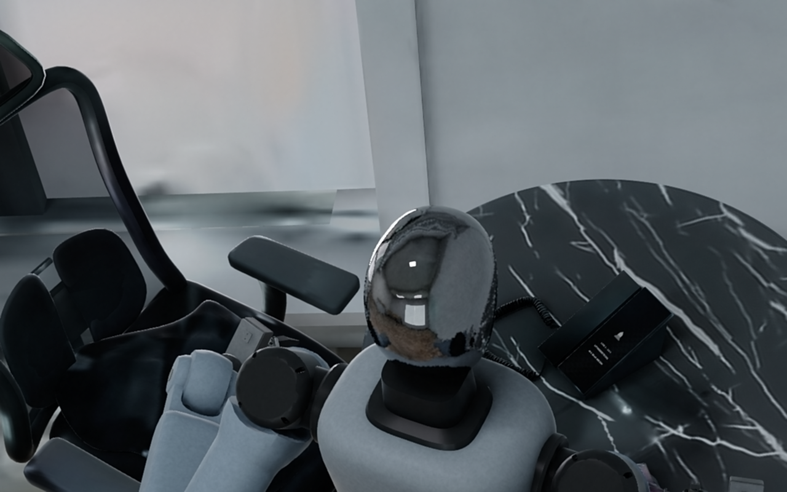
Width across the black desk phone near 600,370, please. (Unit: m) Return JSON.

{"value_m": 0.10}

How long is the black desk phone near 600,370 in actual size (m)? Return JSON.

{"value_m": 0.20}

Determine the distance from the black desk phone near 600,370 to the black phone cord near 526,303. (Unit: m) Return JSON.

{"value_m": 0.21}

